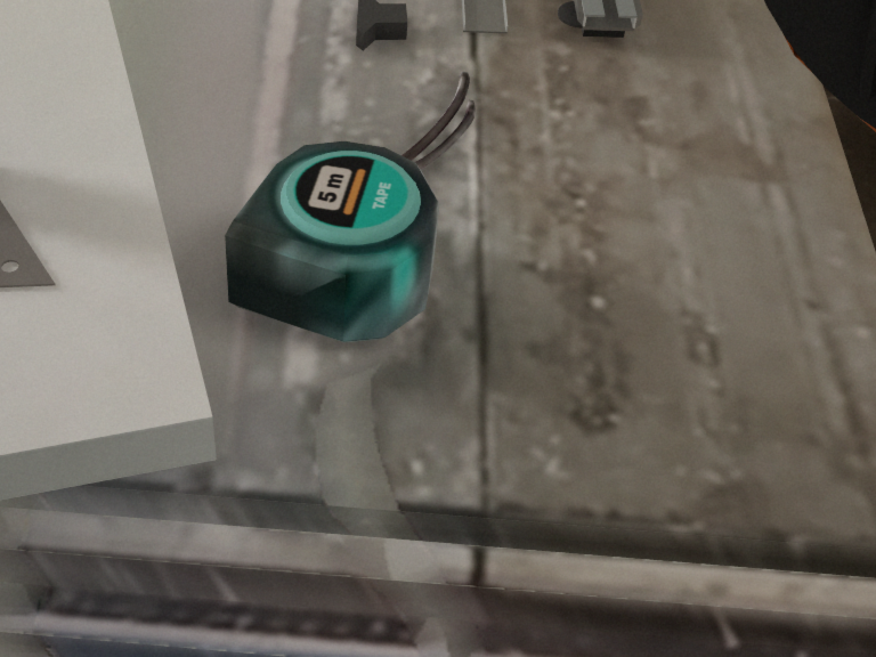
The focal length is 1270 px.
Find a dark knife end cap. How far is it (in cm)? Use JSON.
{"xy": [374, 14], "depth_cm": 56.2}
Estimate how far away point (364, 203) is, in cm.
41.9
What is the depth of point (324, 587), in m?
0.381
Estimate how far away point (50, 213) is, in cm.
40.1
